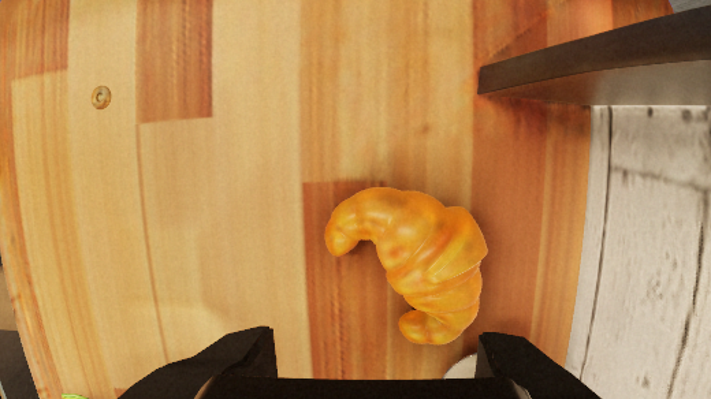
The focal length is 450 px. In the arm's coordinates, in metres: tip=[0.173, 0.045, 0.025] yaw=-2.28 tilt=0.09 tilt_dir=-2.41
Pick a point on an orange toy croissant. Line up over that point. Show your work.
Orange toy croissant: at (454, 248)
Spot straight below the gripper: (361, 286)
Error right in the image: about 0.026 m
Error up in the image: about 0.020 m
Image right, in the arm's axes = (cos(yaw), sin(yaw)) = (cos(-2.28), sin(-2.28)) = (-0.651, -0.759)
Image up, in the arm's axes = (-sin(yaw), cos(yaw)) = (0.759, -0.651)
Move = error right * image right + error up * image up = 0.026 * (-0.651, -0.759) + 0.020 * (0.759, -0.651) = (-0.002, -0.033) m
Target = tip + move = (0.173, 0.045) + (-0.002, -0.033) = (0.171, 0.012) m
Distance to move = sqrt((-0.002)^2 + (-0.033)^2) = 0.033 m
Lined up already (within 0.02 m)? 0.033 >= 0.02, so no
